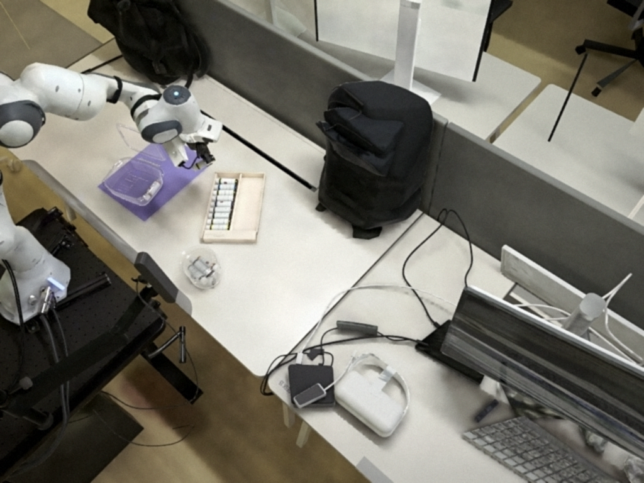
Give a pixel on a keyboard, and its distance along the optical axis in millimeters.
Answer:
(557, 460), 1380 millimeters

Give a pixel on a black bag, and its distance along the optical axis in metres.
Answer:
(161, 47), 2.060 metres

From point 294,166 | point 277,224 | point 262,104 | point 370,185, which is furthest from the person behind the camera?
point 262,104

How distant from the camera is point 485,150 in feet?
4.753

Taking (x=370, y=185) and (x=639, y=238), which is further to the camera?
(x=370, y=185)

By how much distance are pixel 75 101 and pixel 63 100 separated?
0.088 ft

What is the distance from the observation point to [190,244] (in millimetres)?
1803

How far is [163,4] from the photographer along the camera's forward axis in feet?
6.477

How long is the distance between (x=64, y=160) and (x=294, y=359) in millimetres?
1187

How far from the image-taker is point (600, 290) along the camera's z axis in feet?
4.930

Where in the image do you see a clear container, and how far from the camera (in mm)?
(139,174), 1976 mm

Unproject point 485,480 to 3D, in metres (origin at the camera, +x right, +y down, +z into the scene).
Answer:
(0.412, 0.602, 1.372)

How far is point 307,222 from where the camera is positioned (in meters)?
1.827

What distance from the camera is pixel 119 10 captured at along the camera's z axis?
2.024 m

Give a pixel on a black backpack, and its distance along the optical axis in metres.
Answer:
(387, 136), 1.466 metres

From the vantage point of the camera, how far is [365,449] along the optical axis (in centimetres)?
142.7

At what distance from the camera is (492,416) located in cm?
145.7

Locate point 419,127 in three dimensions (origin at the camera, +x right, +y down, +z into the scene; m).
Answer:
(0.267, -0.311, 1.488)

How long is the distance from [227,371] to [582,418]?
1.438 metres

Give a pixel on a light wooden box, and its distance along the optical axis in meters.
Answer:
[249, 182], 1.933 meters

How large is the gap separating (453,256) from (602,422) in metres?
0.638

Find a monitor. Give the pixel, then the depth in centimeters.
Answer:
[590,392], 118.9 centimeters

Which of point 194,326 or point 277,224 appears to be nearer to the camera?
point 277,224
